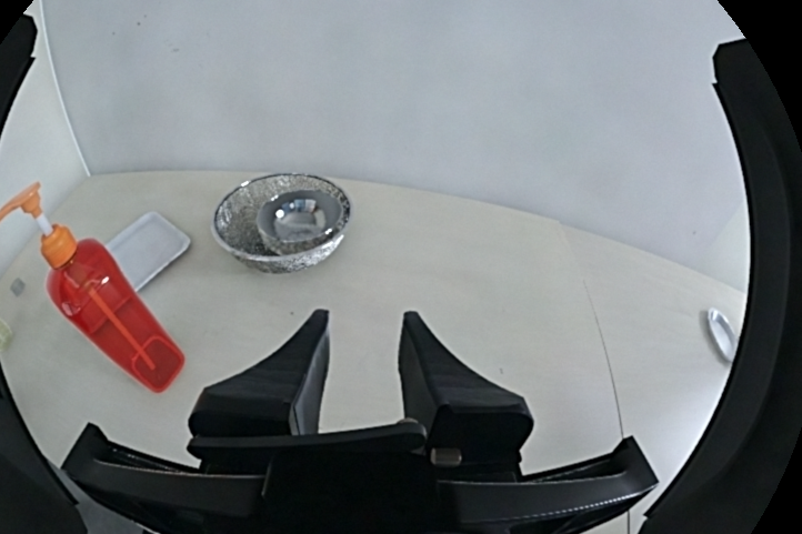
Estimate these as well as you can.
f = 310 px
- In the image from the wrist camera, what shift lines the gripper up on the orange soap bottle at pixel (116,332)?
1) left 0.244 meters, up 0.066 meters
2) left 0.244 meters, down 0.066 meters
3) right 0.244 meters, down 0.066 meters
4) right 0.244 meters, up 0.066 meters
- 2) left 0.244 meters, down 0.066 meters
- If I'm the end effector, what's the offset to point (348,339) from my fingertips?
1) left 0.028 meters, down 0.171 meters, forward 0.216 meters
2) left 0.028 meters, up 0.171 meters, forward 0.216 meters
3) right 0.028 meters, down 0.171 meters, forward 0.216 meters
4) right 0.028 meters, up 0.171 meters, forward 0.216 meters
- 1) left 0.028 meters, down 0.171 meters, forward 0.216 meters
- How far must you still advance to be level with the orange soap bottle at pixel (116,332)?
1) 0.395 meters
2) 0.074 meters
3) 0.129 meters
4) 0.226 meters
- 2) 0.074 meters
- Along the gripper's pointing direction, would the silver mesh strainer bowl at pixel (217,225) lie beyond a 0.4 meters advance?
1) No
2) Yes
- 1) No
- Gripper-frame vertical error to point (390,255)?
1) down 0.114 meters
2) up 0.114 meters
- 1) down 0.114 meters
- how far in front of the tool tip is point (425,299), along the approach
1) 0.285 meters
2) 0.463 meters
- 1) 0.285 meters
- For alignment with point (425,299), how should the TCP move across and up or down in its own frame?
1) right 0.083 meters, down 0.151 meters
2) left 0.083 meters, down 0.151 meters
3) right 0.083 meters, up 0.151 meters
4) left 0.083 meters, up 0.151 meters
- 1) right 0.083 meters, down 0.151 meters
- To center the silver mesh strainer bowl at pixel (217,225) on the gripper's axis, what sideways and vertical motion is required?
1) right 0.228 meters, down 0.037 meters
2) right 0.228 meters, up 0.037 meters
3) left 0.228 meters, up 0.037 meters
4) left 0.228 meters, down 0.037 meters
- 4) left 0.228 meters, down 0.037 meters
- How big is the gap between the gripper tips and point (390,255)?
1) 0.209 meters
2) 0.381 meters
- 2) 0.381 meters
